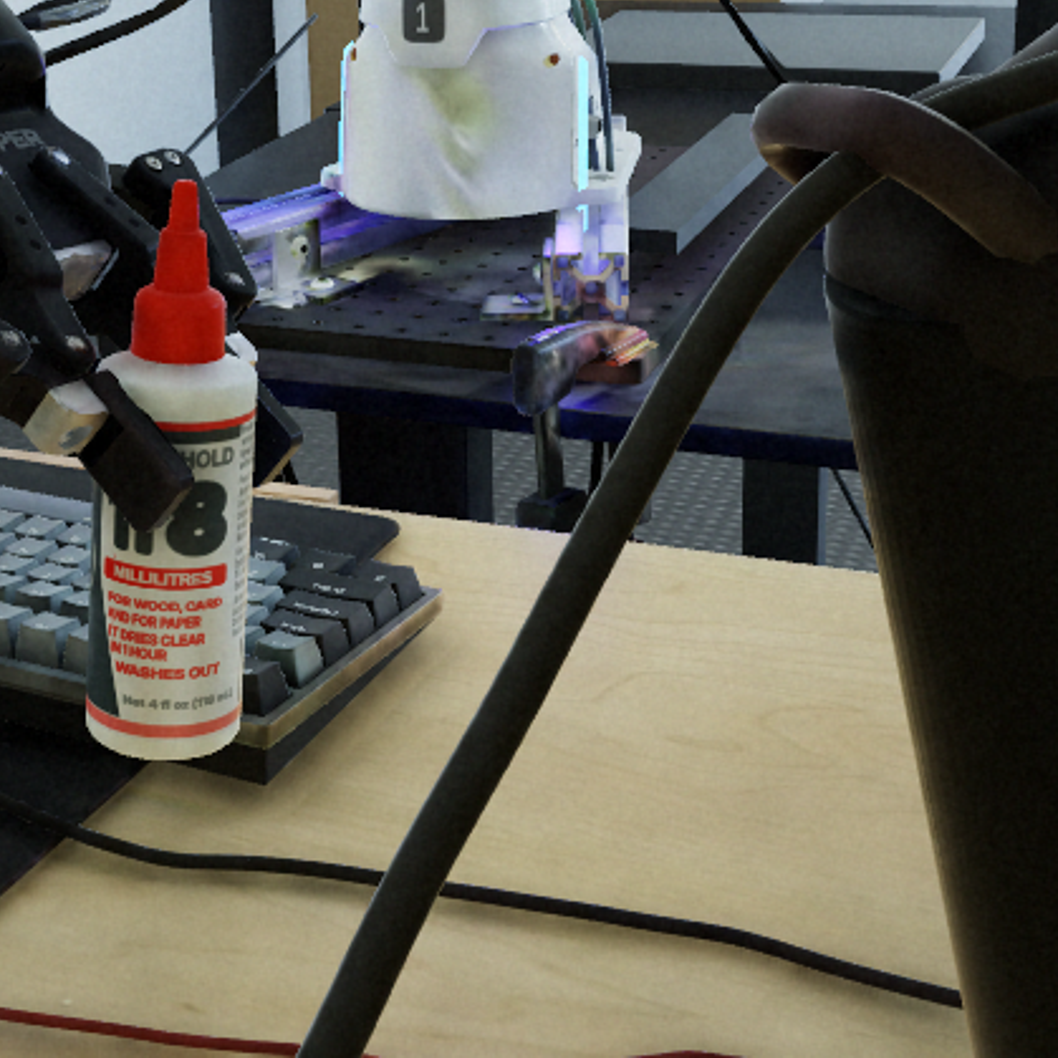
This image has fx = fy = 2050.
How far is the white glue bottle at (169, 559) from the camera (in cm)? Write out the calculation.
Real size ~ 10.4 cm
Edges: (162, 759), (177, 363)
Size in pixels = sqrt((177 - 162)**2 + (759 - 363)**2) = 396 px
Distance = focal length * real size / size in pixels = 2050 * 10.4 / 396 = 53.8 cm
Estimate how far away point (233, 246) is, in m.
0.577
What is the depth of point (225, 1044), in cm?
52.7
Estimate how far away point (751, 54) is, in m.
1.752
